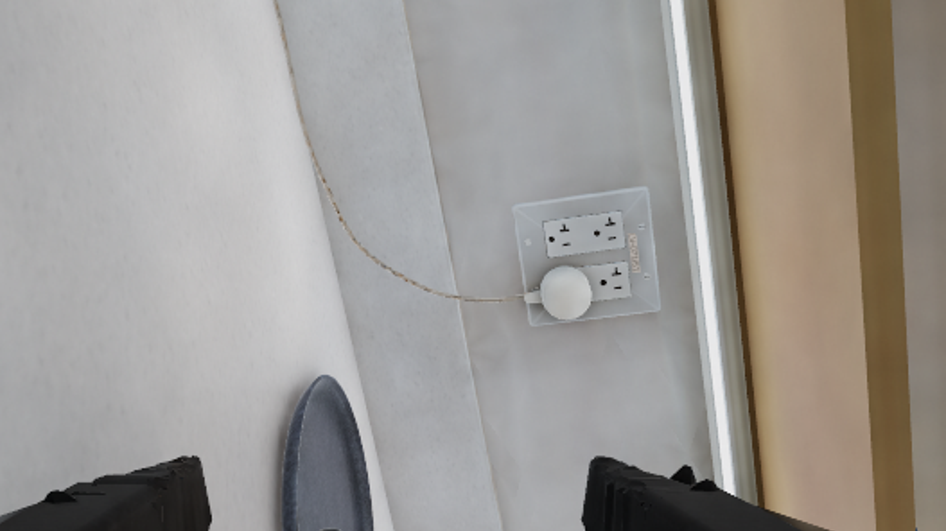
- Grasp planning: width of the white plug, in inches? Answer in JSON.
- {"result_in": 1.7}
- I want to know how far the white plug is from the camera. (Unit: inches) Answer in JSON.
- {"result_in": 29.5}
